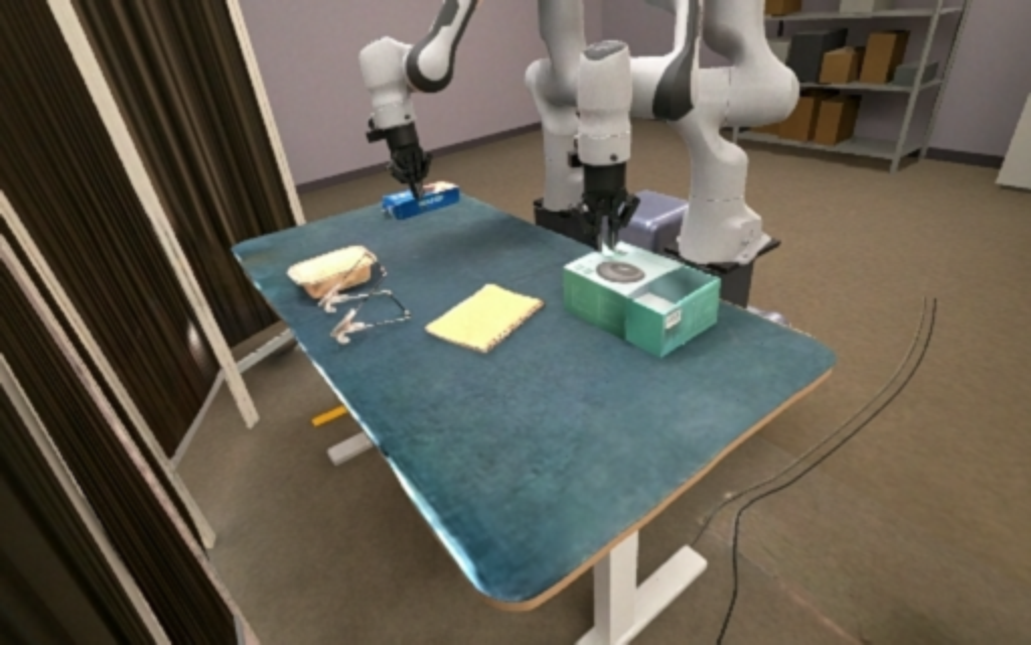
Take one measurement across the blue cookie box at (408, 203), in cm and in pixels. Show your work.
Real span: about 24.9 cm
Opposite edges: (380, 211), (459, 190)
Apparent span = sqrt((459 - 380)^2 + (211 - 190)^2) = 82 px
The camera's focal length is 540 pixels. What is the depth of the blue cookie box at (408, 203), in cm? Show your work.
Depth = focal length * real span / apparent span = 540 * 24.9 / 82 = 164.0 cm
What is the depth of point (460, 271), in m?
1.296
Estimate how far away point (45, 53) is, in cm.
125.6
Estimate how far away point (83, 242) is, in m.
1.271
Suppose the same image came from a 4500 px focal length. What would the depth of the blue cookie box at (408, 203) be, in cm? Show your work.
Depth = focal length * real span / apparent span = 4500 * 24.9 / 82 = 1366.5 cm
